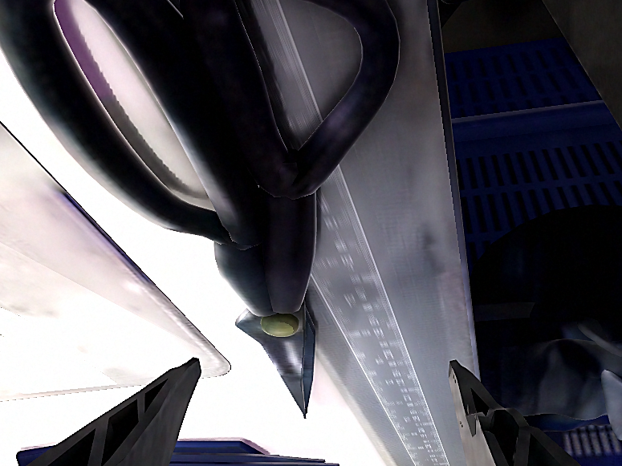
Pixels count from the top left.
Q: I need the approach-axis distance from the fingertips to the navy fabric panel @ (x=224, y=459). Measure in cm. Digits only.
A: 12.0
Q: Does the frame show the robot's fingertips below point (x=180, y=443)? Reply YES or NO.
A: NO
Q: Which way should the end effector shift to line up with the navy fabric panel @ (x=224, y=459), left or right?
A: left
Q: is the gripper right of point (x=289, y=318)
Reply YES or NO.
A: YES
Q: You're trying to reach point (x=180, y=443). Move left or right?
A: left
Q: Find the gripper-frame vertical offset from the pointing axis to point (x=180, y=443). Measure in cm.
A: 18.4 down
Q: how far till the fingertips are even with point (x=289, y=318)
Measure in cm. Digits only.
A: 6.0
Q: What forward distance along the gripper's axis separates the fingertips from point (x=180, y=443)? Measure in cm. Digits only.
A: 12.1
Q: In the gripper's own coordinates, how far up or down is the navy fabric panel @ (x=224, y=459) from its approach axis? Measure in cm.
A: 19.7 down
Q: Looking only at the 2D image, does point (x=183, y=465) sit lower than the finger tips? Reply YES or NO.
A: YES
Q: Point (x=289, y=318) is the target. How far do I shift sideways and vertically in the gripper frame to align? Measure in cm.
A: 1.9 left and 3.3 down
